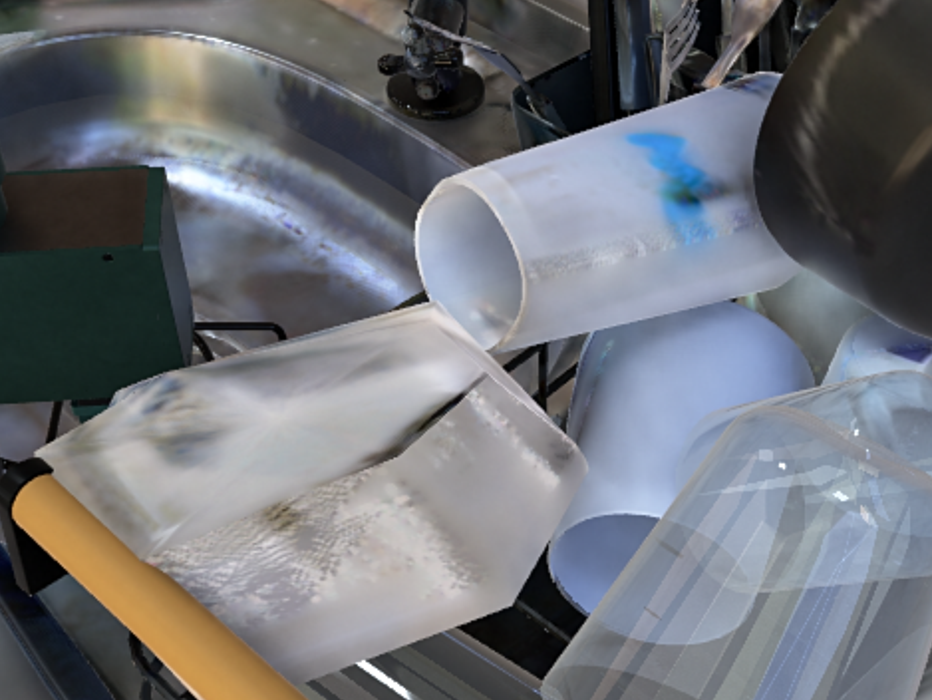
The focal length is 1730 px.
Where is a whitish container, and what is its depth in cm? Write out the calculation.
Position in the image: (436, 492)
Endpoints: (143, 561), (544, 413)
Size in the image = sqrt((544 - 143)^2 + (561 - 413)^2) = 427 px
Physical size ≈ 12.1 cm
Distance from the camera = focal length * physical size / size in the image = 1730 * 12.1 / 427 = 49.0 cm
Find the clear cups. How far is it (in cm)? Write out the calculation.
Position in the image: (839, 571)
Endpoints: (641, 544), (929, 649)
Size in the image = sqrt((929 - 641)^2 + (649 - 544)^2) = 307 px
Physical size ≈ 8.4 cm
Distance from the camera = focal length * physical size / size in the image = 1730 * 8.4 / 307 = 47.3 cm
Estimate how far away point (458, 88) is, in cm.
91.4
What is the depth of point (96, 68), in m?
0.977
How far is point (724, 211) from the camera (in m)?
0.547
